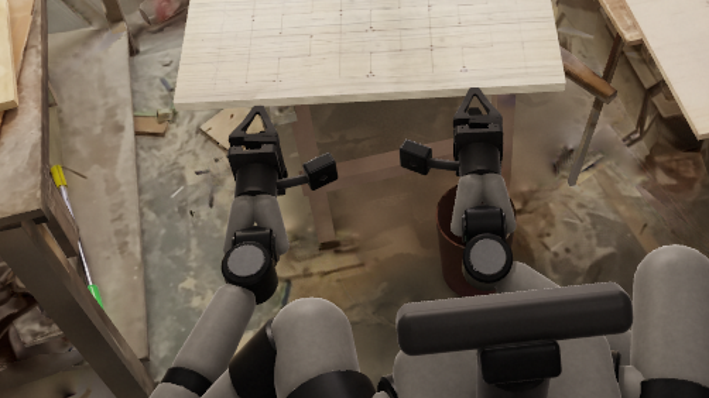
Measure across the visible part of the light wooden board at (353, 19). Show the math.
True size ~ 57.0 cm
Edges: (185, 28), (551, 9)
Size in the image = sqrt((551 - 185)**2 + (28 - 9)**2) = 366 px
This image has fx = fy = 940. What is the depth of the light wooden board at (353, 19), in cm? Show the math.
Distance from the camera = focal length * true size / size in the image = 940 * 57.0 / 366 = 146.4 cm
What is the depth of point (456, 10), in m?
1.468
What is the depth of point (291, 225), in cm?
222.4
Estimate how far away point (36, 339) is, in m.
1.770
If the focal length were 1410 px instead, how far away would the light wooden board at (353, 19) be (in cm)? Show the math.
Distance from the camera = focal length * true size / size in the image = 1410 * 57.0 / 366 = 219.6 cm
